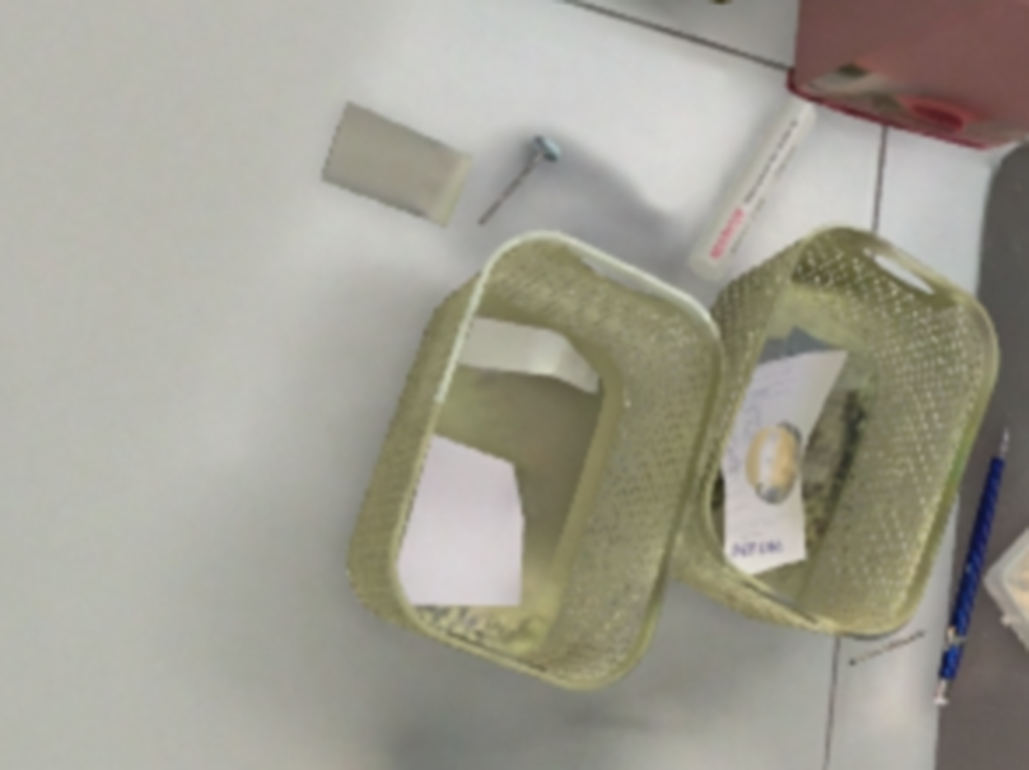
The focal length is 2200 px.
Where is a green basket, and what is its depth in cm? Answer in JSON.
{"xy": [484, 407], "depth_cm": 95.7}
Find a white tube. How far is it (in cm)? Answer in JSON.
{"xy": [799, 120], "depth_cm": 104.8}
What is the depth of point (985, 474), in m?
1.103
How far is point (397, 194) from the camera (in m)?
0.946
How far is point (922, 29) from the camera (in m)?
0.976
